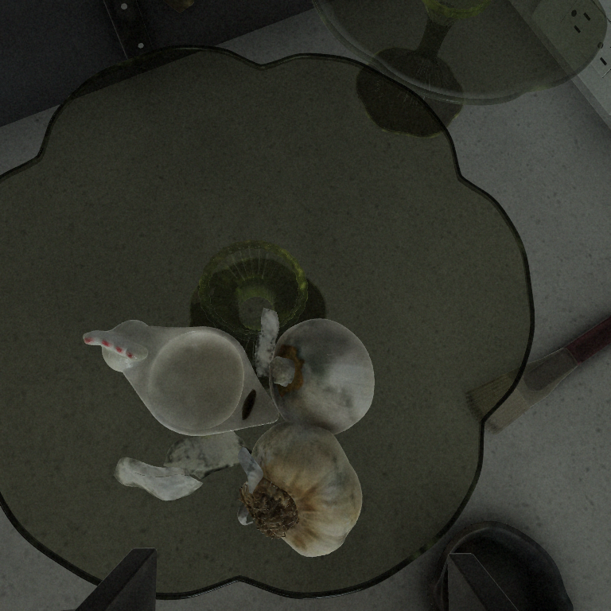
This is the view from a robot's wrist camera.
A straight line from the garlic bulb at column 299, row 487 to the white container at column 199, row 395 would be 2.7 inches long.
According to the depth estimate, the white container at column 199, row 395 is 8.3 inches from the camera.
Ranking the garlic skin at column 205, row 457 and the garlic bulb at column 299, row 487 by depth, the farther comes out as the garlic skin.
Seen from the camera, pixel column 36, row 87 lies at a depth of 14.2 inches.
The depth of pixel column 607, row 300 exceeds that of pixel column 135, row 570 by 10.4 inches.
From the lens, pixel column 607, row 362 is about 14.3 inches away.
